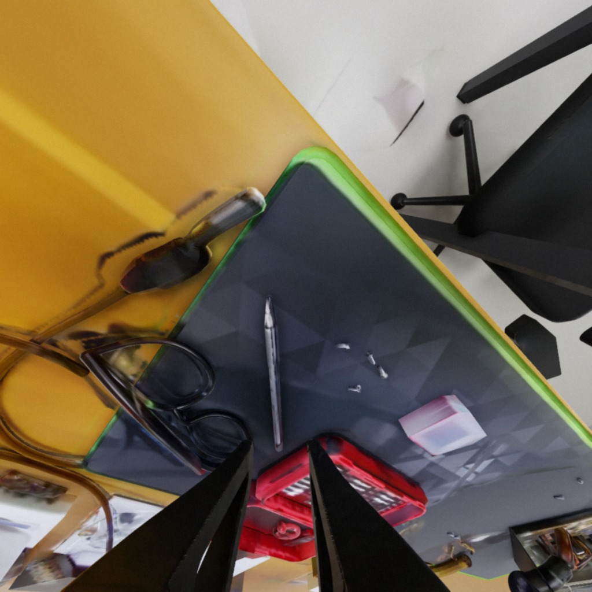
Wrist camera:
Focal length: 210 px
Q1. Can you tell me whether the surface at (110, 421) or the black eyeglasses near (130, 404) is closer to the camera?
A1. The black eyeglasses near (130, 404)

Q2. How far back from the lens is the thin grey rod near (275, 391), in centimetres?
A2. About 15.3 cm

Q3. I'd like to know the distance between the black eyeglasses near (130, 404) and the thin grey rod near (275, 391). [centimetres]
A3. About 8.9 cm

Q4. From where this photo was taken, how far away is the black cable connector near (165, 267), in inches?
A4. About 3.9 in

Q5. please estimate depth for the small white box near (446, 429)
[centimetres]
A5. About 16.8 cm

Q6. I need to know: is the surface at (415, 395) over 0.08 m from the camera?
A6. Yes

